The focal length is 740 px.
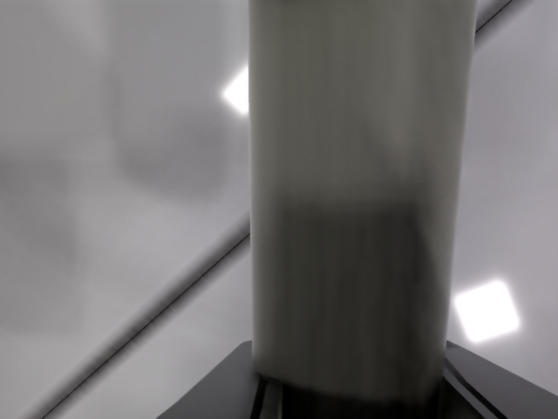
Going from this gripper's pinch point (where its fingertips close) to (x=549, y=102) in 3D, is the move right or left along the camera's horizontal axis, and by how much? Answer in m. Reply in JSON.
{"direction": "right", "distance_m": 0.043}

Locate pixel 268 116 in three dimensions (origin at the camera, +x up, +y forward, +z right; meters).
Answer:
(0.007, 0.053, -0.001)

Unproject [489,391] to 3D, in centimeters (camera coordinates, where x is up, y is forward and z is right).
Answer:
(-1.4, 5.9, 1.7)

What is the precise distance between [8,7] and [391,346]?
0.342 feet

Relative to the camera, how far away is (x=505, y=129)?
0.14 meters

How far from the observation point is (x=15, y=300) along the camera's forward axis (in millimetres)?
155

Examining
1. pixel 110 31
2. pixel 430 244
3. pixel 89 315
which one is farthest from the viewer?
pixel 89 315

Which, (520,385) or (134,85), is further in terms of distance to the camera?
(134,85)

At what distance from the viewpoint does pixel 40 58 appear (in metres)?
0.13

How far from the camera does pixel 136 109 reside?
0.14m

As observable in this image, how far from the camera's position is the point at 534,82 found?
0.444ft

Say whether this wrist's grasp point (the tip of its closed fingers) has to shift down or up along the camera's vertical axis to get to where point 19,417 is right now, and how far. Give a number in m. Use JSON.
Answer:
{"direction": "down", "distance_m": 0.027}

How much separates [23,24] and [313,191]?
0.322 feet

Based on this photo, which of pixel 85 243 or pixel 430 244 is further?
pixel 85 243

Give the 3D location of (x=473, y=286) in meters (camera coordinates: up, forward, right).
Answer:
(-0.016, 0.152, 0.040)

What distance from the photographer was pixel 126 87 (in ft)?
0.45

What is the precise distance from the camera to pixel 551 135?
139mm

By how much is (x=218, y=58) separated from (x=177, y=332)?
0.06 metres

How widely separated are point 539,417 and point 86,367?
12.7 cm

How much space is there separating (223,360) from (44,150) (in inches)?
3.42

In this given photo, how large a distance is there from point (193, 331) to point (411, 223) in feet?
0.36

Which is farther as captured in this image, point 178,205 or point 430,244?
point 178,205

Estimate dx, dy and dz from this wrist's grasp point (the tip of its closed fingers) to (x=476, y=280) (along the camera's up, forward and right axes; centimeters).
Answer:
(0.5, 7.3, 3.4)

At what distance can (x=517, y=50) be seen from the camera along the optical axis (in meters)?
0.13

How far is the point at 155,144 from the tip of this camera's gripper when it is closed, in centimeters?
7.6

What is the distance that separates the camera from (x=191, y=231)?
148mm

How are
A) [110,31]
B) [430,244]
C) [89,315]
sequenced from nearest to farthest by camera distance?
[430,244] → [110,31] → [89,315]
